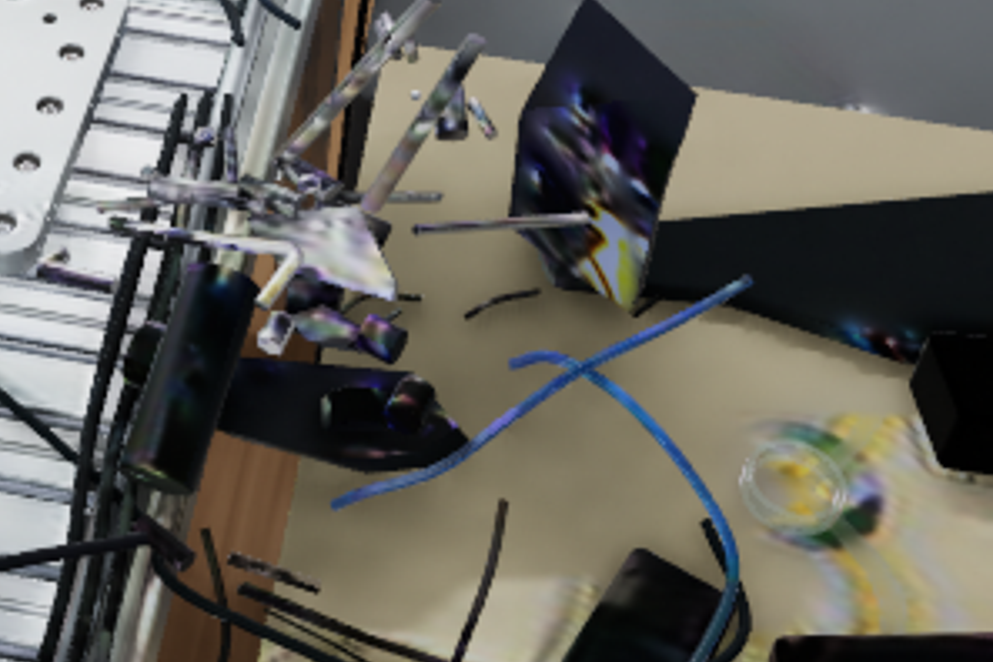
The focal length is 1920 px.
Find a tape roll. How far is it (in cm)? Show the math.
Position in the image: (770, 509)
Edges: (745, 464), (840, 511)
Apparent size = √((840 - 745)² + (511 - 464)²) = 106 px
Actual size ≈ 4.7 cm
Distance from the camera = focal length · actual size / apparent size = 1920 · 4.7 / 106 = 85.1 cm
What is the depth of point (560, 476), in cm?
90.6
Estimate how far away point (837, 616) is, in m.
0.855
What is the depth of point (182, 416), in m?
0.826
